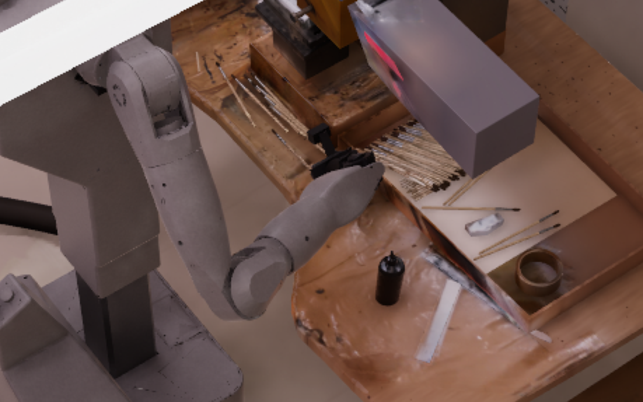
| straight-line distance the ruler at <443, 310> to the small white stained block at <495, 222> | 0.2 m. |
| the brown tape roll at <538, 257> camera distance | 4.3 m. |
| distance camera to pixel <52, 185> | 4.3 m. |
